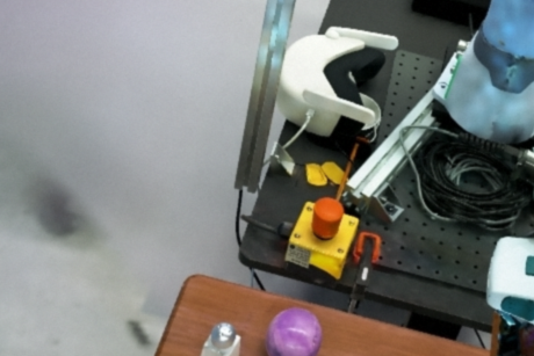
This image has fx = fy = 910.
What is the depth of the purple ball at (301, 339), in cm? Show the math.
Real size ≈ 5.9 cm
Edges: (266, 339), (321, 339)
Size in pixels = 321 − 266 = 55 px
Depth = focal length × real size ÷ size in pixels = 910 × 5.9 ÷ 55 = 97.6 cm
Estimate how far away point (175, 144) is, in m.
2.247
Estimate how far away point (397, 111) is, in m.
1.406
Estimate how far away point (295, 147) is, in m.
1.319
